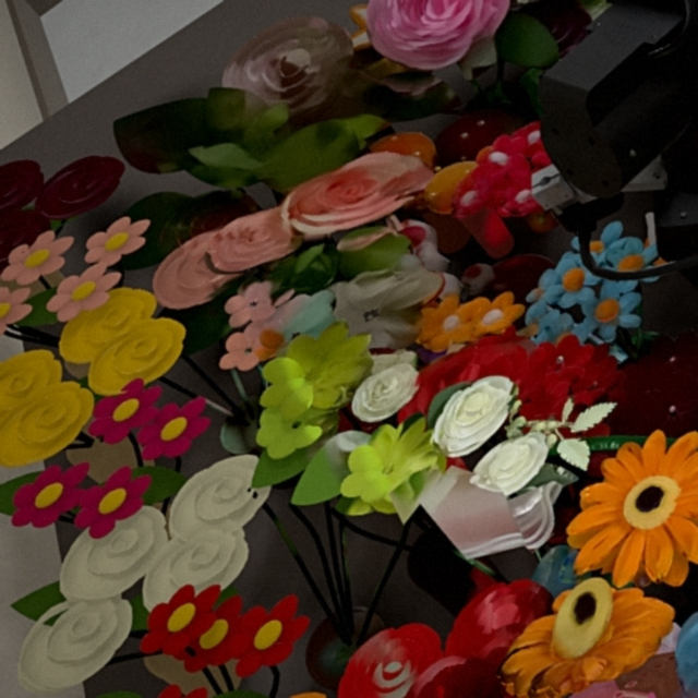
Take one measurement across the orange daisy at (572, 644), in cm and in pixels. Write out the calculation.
Actual size ≈ 8.5 cm
Edge pixels: (504, 683), (656, 598)
Size in pixels = √((656 − 504)² + (683 − 598)²) = 174 px
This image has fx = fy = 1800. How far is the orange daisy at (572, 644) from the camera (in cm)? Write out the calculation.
Depth = focal length × actual size ÷ size in pixels = 1800 × 8.5 ÷ 174 = 87.9 cm
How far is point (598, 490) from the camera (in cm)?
97.7
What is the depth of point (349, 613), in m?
1.125
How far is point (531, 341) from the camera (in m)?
1.033
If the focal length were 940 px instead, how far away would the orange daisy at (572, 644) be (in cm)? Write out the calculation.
Depth = focal length × actual size ÷ size in pixels = 940 × 8.5 ÷ 174 = 45.9 cm
